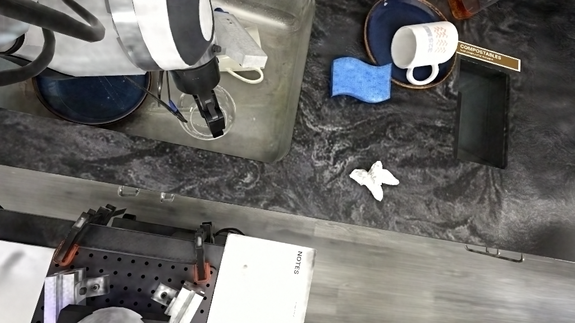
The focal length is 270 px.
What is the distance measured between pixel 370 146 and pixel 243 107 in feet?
1.025

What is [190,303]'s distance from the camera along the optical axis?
1.658ft

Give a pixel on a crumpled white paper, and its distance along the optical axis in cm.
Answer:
[380, 175], 50.8 cm

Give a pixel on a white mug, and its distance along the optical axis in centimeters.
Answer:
[414, 41], 58.4 centimeters

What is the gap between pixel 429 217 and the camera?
0.562 meters

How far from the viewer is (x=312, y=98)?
0.538 metres

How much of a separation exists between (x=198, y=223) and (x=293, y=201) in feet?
3.002

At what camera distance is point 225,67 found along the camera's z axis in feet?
2.005

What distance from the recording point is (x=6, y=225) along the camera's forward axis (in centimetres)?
50.7

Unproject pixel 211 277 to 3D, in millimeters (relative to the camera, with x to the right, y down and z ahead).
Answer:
(-157, 241, 559)

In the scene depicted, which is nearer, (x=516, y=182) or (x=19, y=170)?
(x=516, y=182)

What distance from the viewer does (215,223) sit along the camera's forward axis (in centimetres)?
129.6

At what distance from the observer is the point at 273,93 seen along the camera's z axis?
2.209 ft

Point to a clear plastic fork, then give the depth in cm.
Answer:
[109,88], 57.0 cm

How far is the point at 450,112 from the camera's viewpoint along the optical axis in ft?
1.988

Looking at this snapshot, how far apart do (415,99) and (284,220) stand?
0.940m

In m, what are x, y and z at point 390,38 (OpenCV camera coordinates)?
(0.224, -0.268, 0.586)

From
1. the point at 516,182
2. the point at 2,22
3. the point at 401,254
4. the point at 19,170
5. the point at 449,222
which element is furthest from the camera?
the point at 401,254

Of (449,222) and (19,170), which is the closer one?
(449,222)

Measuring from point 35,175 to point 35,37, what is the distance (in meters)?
1.303

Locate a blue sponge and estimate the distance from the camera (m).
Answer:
(357, 72), 0.524 m
